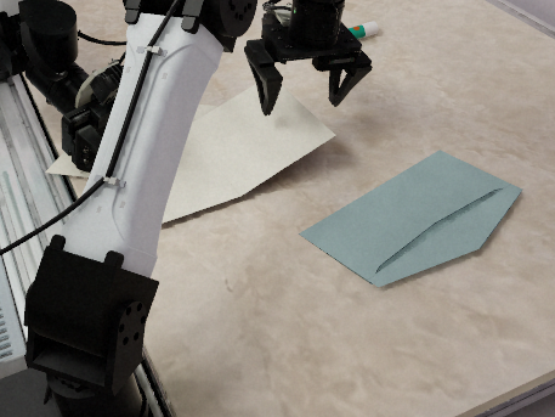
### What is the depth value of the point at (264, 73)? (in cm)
90.2

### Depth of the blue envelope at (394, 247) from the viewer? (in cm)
81.6

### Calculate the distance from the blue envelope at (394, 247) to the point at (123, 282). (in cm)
32.5

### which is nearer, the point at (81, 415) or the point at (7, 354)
point at (81, 415)

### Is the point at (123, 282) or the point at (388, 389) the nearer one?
point at (123, 282)

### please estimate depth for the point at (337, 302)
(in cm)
76.7

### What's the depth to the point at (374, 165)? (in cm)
94.0

